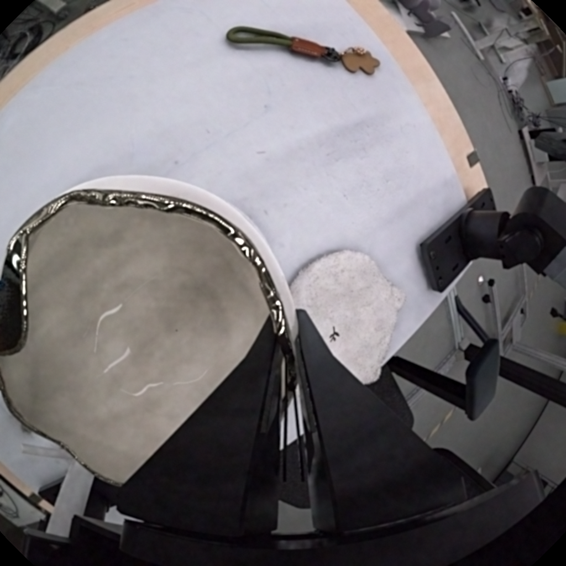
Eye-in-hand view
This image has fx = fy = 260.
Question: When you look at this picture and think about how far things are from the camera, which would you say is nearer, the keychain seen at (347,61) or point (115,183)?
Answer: point (115,183)

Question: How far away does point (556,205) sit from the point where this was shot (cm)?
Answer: 15.2

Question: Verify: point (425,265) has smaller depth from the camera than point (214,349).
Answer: no

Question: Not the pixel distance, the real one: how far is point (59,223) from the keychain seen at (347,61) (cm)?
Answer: 30.3

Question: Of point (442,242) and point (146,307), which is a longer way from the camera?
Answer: point (442,242)

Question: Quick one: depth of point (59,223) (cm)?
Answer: 7.0

